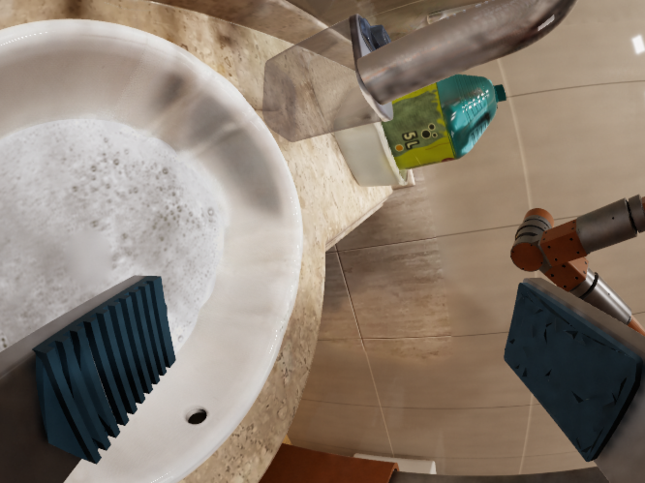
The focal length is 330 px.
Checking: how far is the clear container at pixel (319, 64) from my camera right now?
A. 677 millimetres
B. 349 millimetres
B
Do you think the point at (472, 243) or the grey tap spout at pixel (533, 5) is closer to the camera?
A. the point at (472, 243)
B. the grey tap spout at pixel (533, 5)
B
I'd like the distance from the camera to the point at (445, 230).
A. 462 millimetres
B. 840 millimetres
B
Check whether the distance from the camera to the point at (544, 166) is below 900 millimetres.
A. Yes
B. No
A
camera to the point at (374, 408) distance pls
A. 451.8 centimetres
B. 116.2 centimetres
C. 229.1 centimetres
B
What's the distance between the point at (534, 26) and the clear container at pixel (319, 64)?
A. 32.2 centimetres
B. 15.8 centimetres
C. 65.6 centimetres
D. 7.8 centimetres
A
